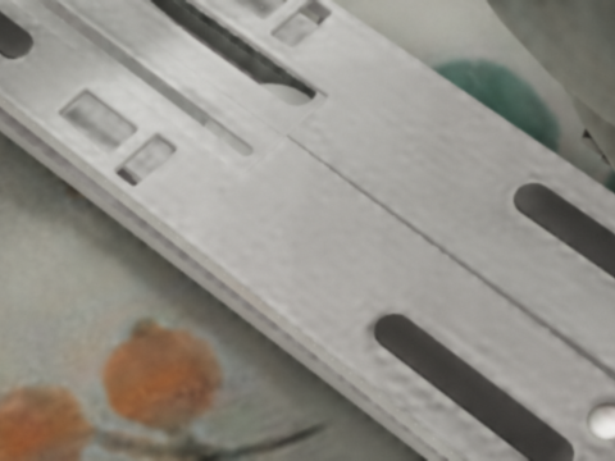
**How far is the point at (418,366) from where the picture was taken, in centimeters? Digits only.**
52.3

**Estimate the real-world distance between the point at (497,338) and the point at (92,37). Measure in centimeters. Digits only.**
11.4

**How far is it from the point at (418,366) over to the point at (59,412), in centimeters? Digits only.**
7.2

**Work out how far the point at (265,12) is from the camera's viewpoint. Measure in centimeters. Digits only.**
57.8

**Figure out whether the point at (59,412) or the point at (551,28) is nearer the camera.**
point at (551,28)

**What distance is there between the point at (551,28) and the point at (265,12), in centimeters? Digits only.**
38.2

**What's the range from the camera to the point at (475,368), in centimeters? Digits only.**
52.2

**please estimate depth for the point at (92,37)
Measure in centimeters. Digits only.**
58.3

